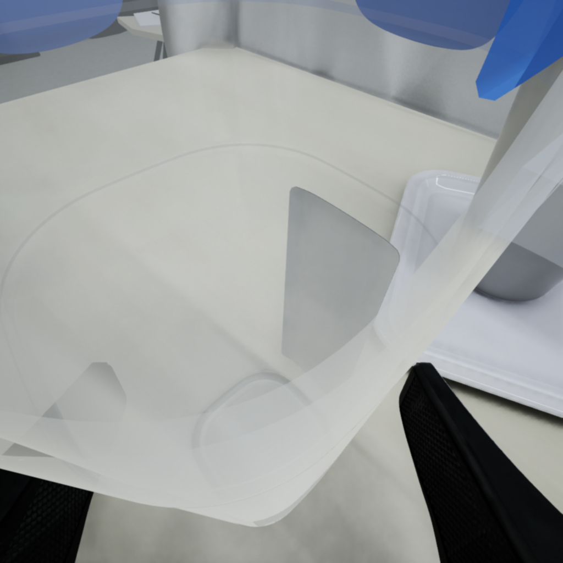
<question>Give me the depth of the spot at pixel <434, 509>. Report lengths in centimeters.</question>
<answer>9.2 cm</answer>
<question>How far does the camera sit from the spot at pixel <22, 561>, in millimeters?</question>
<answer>72 mm</answer>
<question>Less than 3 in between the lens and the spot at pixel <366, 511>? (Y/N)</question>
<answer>N</answer>
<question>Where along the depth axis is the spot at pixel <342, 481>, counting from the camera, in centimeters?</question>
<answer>14.7 cm</answer>
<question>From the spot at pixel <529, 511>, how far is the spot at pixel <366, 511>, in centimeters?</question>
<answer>9.1 cm</answer>
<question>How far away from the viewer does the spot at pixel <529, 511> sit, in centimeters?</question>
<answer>6.6 cm</answer>
